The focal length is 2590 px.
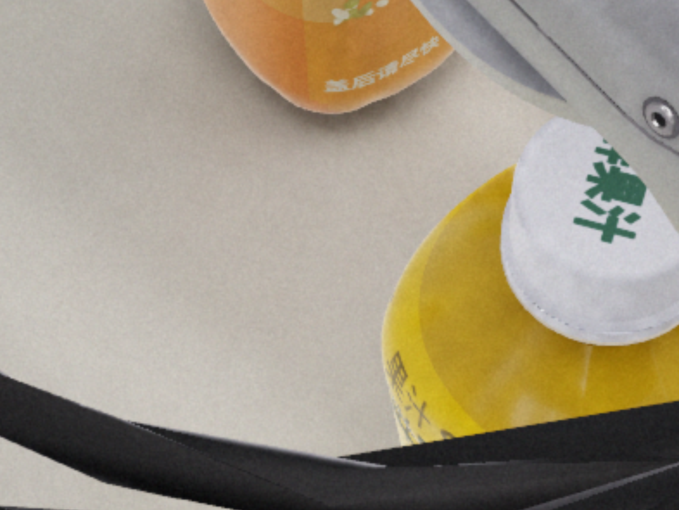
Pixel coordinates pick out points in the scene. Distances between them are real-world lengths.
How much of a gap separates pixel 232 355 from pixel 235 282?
0.02 metres

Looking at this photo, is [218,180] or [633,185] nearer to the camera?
[633,185]

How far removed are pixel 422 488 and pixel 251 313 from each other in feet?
1.15

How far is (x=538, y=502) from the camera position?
186 millimetres

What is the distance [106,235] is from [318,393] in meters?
0.06

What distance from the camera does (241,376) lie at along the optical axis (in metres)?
0.53

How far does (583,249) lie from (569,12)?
0.14 meters

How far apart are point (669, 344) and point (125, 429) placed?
0.20m

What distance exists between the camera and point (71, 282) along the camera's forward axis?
0.54 meters

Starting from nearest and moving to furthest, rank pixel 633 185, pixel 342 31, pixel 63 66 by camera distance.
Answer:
pixel 633 185 < pixel 342 31 < pixel 63 66

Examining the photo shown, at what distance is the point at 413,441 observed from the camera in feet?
1.34

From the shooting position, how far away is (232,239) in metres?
0.54

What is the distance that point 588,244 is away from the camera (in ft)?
1.16

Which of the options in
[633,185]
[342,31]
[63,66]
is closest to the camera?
[633,185]

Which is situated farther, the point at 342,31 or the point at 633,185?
the point at 342,31

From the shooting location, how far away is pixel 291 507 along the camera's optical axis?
185 mm

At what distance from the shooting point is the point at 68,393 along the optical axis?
0.53 meters

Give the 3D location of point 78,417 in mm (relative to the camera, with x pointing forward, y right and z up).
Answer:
(185, -19, -12)

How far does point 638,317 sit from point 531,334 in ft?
0.06

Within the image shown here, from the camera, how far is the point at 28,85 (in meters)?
0.56

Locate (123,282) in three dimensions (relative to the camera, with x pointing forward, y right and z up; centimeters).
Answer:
(54.0, -4.5, -0.6)

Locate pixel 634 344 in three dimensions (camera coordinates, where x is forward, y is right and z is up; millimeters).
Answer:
(372, 43, -13)
